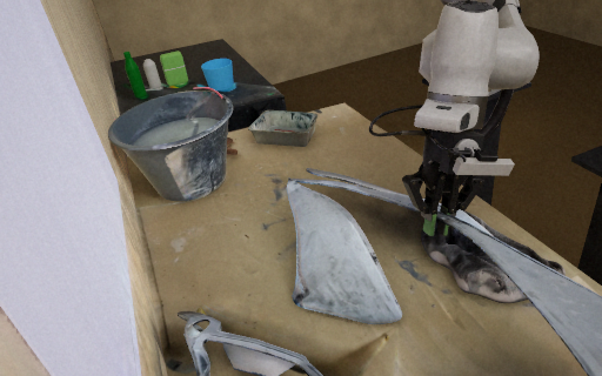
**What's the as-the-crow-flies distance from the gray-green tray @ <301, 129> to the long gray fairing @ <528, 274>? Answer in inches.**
35.7 in

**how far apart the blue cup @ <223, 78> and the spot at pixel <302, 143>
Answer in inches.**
27.5 in

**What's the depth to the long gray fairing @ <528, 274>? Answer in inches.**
23.0 in

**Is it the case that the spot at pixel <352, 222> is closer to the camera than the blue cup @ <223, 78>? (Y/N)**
Y

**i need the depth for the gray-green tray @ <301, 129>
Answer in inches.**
55.0 in

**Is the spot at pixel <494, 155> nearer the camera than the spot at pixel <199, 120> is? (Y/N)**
Y

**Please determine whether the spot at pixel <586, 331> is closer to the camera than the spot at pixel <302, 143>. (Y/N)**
Y

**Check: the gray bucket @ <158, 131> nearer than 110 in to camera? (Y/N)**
Y

